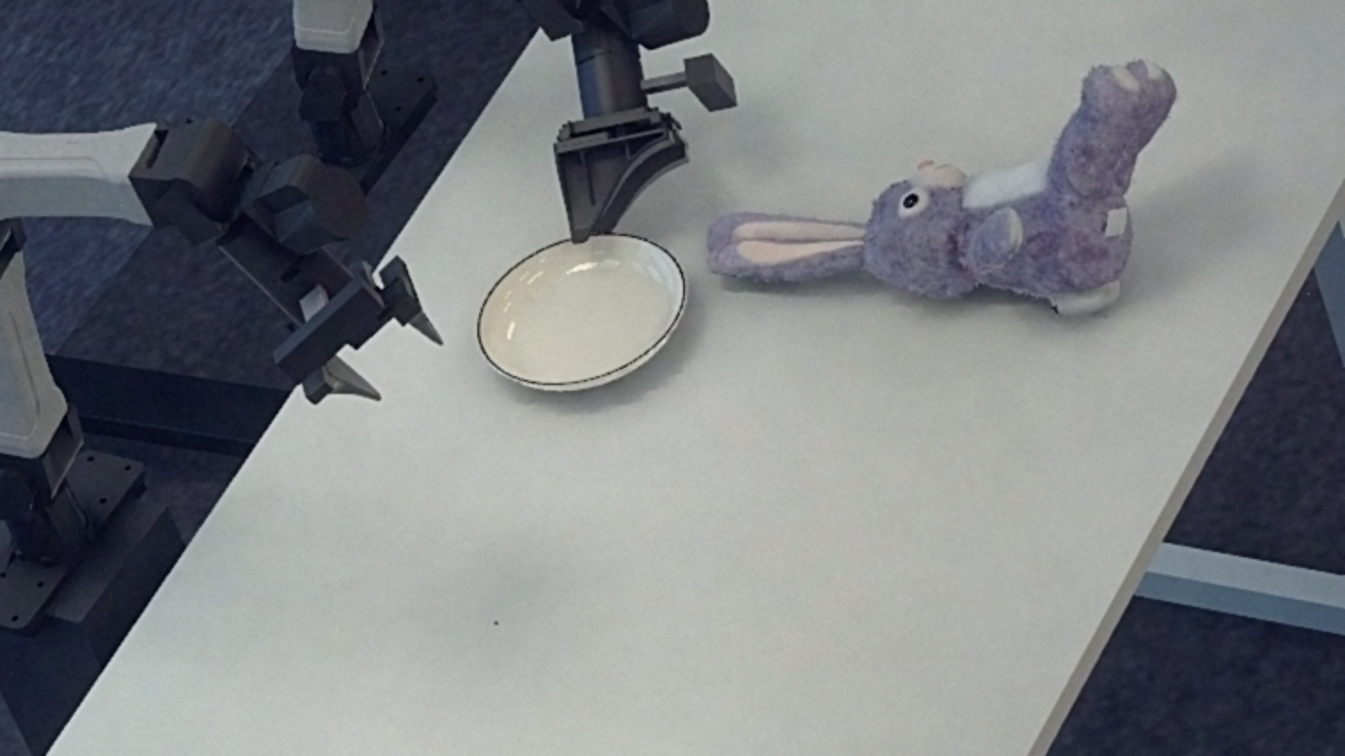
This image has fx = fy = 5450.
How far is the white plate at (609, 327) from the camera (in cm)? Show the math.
Real size: about 18.3 cm
Edge pixels: (486, 360), (679, 263)
Size in the image = sqrt((679 - 486)^2 + (360 - 263)^2) = 216 px
Distance from the camera = focal length * real size / size in the image = 5450 * 18.3 / 216 = 461.7 cm
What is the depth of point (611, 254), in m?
4.653
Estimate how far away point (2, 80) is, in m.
6.372
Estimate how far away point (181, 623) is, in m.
4.514
